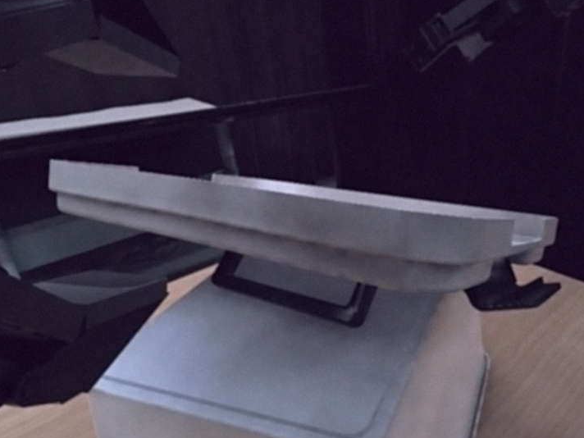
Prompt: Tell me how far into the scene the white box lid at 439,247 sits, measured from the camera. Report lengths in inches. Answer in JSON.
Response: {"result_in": 5.6}

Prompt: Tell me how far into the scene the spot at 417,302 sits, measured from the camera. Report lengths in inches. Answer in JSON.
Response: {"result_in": 9.8}

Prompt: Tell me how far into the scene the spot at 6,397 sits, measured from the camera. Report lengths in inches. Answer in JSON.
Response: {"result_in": 4.3}

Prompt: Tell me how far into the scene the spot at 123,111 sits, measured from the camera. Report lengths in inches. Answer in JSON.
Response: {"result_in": 78.5}

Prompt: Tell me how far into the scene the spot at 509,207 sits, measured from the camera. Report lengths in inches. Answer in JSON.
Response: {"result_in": 61.8}

